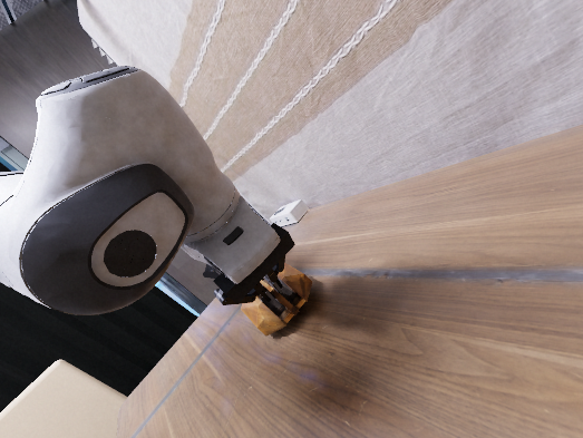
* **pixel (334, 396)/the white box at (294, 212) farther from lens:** white box at (294, 212)
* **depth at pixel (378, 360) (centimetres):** 26.9
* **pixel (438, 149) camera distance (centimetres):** 48.2
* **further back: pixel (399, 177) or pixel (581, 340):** pixel (399, 177)
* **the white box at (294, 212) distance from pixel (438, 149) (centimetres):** 45.4
